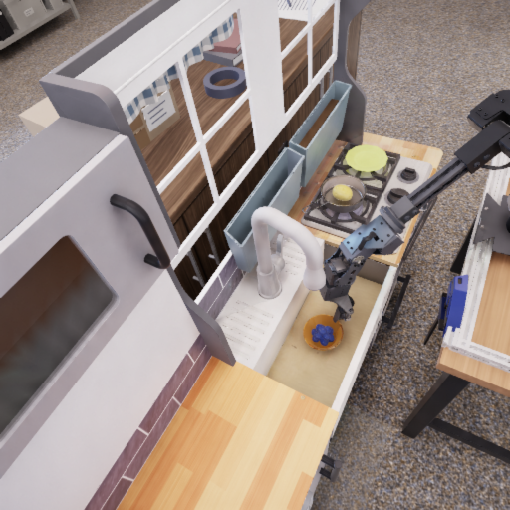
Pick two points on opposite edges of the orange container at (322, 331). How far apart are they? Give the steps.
Physical size ≈ 8.0 cm
Edge pixels: (305, 340), (340, 323)
Size in pixels = √((340 − 305)² + (340 − 323)²) = 39 px
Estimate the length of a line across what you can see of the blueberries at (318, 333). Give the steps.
Physical size ≈ 4.7 cm
Edge pixels: (310, 331), (333, 337)
Size in pixels = √((333 − 310)² + (337 − 331)²) = 24 px
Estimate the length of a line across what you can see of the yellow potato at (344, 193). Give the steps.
Physical size ≈ 4.4 cm
Edge pixels: (332, 190), (352, 195)
Size in pixels = √((352 − 332)² + (195 − 190)²) = 21 px
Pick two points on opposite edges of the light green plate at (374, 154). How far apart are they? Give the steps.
Physical size ≈ 9.8 cm
Edge pixels: (345, 158), (388, 158)
Size in pixels = 388 − 345 = 43 px
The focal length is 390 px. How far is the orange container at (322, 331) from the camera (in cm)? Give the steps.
Depth = focal length × physical size / size in pixels = 390 × 8.0 / 39 = 80.0 cm
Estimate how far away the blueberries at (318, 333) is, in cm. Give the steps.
Depth = focal length × physical size / size in pixels = 390 × 4.7 / 24 = 76.4 cm
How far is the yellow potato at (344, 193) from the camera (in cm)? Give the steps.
Depth = focal length × physical size / size in pixels = 390 × 4.4 / 21 = 81.7 cm
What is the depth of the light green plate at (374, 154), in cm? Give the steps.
Depth = focal length × physical size / size in pixels = 390 × 9.8 / 43 = 88.9 cm
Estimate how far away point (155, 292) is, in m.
0.483
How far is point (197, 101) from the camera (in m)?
0.959
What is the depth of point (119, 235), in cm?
33.0
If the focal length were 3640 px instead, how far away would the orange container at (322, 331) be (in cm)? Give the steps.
Depth = focal length × physical size / size in pixels = 3640 × 8.0 / 39 = 746.7 cm
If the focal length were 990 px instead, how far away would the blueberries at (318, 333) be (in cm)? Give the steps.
Depth = focal length × physical size / size in pixels = 990 × 4.7 / 24 = 193.9 cm
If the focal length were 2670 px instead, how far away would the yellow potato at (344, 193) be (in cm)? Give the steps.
Depth = focal length × physical size / size in pixels = 2670 × 4.4 / 21 = 559.4 cm
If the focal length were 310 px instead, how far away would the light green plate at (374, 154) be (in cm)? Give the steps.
Depth = focal length × physical size / size in pixels = 310 × 9.8 / 43 = 70.7 cm
